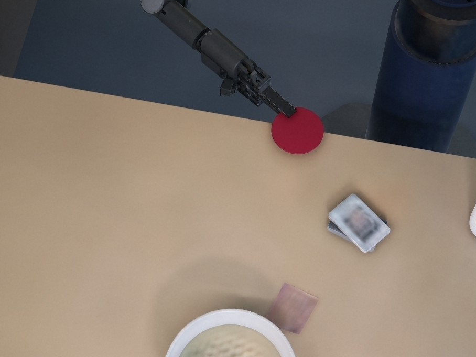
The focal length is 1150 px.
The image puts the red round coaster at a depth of 7 feet.
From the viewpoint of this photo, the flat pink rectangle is 6 feet away.
